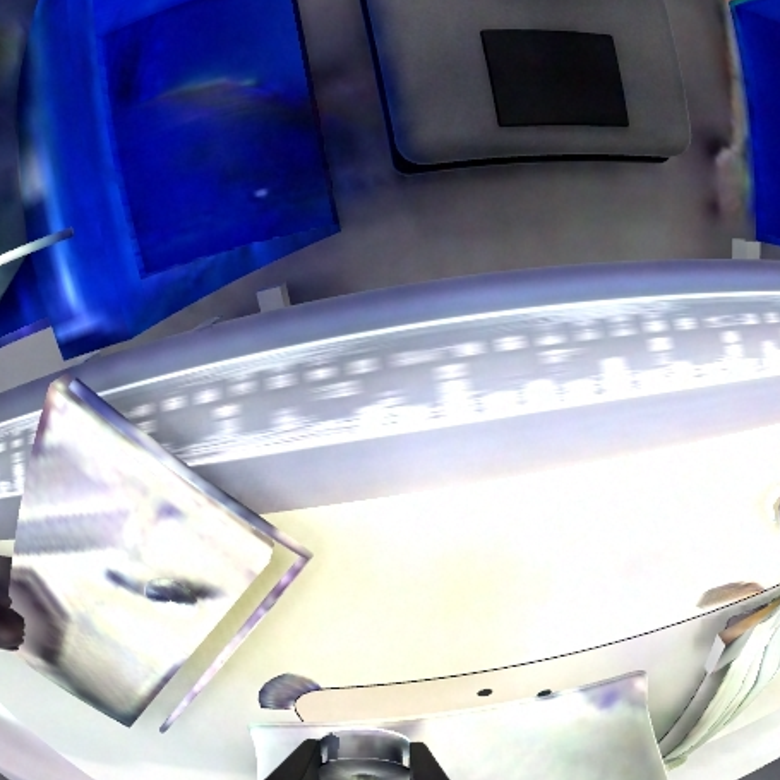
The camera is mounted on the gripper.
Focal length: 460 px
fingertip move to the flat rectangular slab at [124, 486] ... 2.1in left, 2.3in up, 0.6in forward
